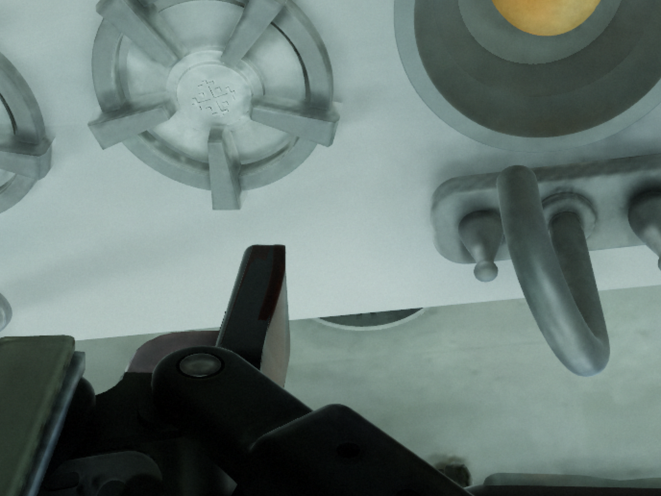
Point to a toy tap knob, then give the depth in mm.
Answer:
(652, 208), 495 mm

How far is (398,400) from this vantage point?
127.3 cm

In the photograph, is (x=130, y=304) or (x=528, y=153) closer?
(x=528, y=153)

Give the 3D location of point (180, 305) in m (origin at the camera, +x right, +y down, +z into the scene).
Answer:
(-0.099, 0.038, 0.606)

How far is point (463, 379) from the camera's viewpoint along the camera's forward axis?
1239mm

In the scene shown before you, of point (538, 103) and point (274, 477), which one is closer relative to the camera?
point (274, 477)

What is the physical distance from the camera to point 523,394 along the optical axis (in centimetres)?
124.8

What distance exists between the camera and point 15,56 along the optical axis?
510 millimetres

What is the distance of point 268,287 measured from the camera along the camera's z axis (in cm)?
13.9

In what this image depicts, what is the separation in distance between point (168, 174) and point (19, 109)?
0.09 m

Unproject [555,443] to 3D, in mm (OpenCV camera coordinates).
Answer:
(330, 287, 1301)

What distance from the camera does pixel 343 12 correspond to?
478 mm

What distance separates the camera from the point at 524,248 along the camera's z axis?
38.5 centimetres

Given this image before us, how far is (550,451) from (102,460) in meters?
1.28

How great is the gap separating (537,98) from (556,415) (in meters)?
0.83

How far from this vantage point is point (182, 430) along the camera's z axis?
4.27 inches

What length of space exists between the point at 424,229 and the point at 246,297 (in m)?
0.42
